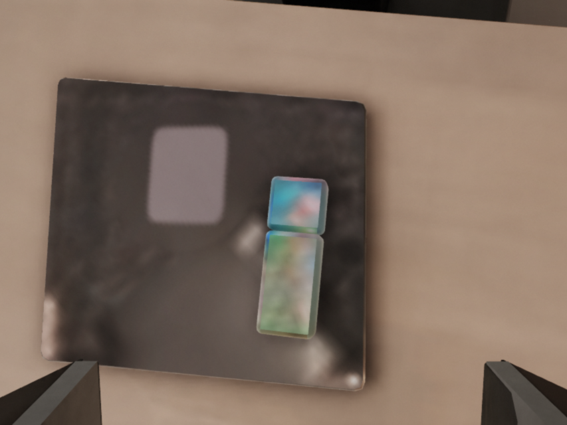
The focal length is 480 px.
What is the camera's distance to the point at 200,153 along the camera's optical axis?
27.9cm

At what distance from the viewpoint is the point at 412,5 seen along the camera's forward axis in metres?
0.862

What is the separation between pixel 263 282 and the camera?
24.6 centimetres

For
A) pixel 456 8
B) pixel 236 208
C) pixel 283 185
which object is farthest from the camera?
pixel 456 8

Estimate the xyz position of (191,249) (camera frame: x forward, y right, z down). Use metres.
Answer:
(0.272, -0.052, 0.021)

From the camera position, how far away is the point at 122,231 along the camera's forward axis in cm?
28.0

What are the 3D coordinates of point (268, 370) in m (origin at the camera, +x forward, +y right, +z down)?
(0.256, -0.008, 0.084)

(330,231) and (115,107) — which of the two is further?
(115,107)

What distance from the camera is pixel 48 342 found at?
278mm

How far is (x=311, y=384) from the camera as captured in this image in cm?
25.2

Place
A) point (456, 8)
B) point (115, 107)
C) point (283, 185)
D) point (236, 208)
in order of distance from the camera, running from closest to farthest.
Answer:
point (283, 185), point (236, 208), point (115, 107), point (456, 8)

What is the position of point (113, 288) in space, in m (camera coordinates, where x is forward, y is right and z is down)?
(0.276, -0.098, 0.044)

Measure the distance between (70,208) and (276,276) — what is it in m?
0.136

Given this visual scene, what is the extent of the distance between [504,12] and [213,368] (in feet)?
2.760

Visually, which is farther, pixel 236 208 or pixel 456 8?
pixel 456 8

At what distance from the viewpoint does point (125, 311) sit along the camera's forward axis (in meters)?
0.273

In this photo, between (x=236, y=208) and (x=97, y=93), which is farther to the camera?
(x=97, y=93)

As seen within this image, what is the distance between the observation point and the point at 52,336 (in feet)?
0.912

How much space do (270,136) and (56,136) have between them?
0.439 ft

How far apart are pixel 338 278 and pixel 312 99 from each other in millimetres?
101

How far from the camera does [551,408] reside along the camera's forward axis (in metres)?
0.107

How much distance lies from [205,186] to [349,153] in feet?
0.274

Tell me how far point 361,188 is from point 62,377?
179 mm
